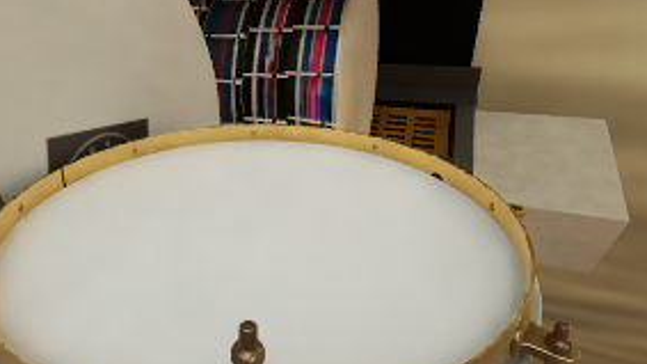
The direct distance between the surface at (1, 42) and the metal tension rod at (245, 353) works out to 10 in.
The direct distance between the surface at (243, 289) and the surface at (190, 133) works out to 9 in.
The direct distance between the surface at (24, 236) and the surface at (483, 131) works out to 45 in.
The direct distance between the surface at (586, 259) and the surface at (542, 252) works out to 3 in.
From the camera, the surface at (483, 131) is more distant than the metal tension rod at (245, 353) by 43 in.
Of the two, the surface at (190, 133) and the surface at (1, 42), the farther is the surface at (190, 133).
